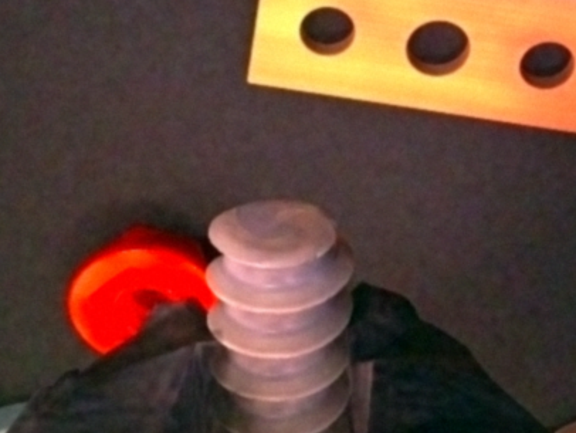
Which is further off, the point at (176, 90) or the blue-headed bolt at (268, 393)?
=> the point at (176, 90)
Which is further off, the point at (199, 207) or the point at (268, 260)?
=> the point at (199, 207)
Which is further off, the point at (217, 409) or the point at (117, 199)?
=> the point at (117, 199)
Not the pixel distance, the real one: how far is the point at (199, 207) from the point at (457, 287)? [centimeters] A rough figure will do.
=> 6 cm
From this vantage point, how far off is the point at (368, 183)? [centimeters] A rough figure will do.
=> 28 cm
Could you tell me how far apart the point at (117, 199) and the blue-headed bolt at (268, 393) really are? [centimeters] A rough figure will do.
=> 19 cm
How far is it from the point at (217, 409) over to the point at (176, 90)? [centimeters] A rough figure will do.
=> 16 cm
is the point at (457, 287) further away than 20 cm from cam
=> yes
